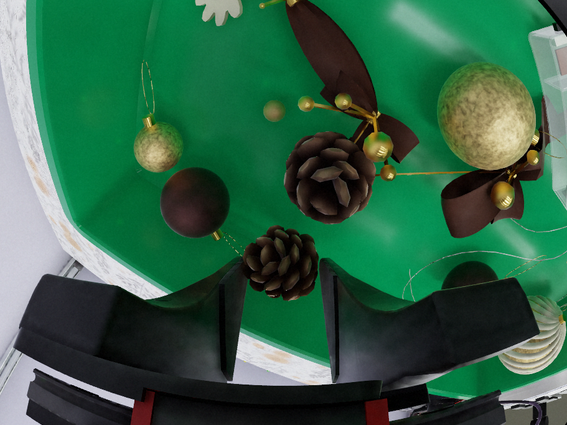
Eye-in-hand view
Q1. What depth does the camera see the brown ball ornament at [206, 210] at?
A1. 12.7 cm

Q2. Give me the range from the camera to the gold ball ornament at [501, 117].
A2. 5.4 cm

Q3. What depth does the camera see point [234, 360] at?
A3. 11.3 cm

